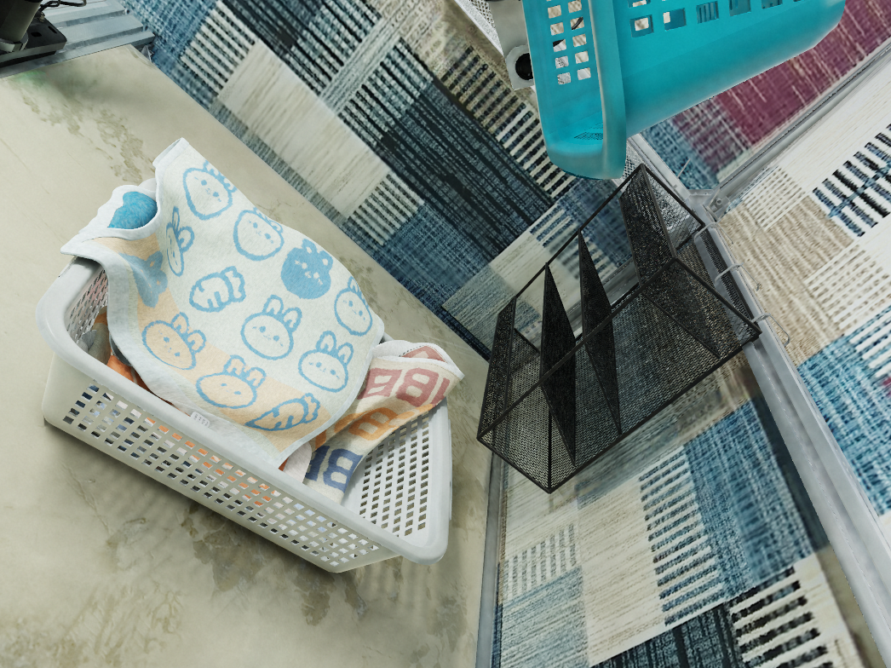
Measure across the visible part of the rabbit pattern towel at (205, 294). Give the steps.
True span: about 26.1 cm
Opposite edges: (98, 210), (349, 407)
Apparent span = sqrt((349 - 98)^2 + (407 - 210)^2) = 319 px
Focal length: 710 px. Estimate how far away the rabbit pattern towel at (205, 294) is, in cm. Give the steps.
Distance = focal length * true span / apparent span = 710 * 26.1 / 319 = 58.1 cm
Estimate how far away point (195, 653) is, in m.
0.498
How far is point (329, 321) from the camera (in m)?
0.683
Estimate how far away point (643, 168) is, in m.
0.909
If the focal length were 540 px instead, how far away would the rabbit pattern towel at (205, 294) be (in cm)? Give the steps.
Distance = focal length * true span / apparent span = 540 * 26.1 / 319 = 44.2 cm
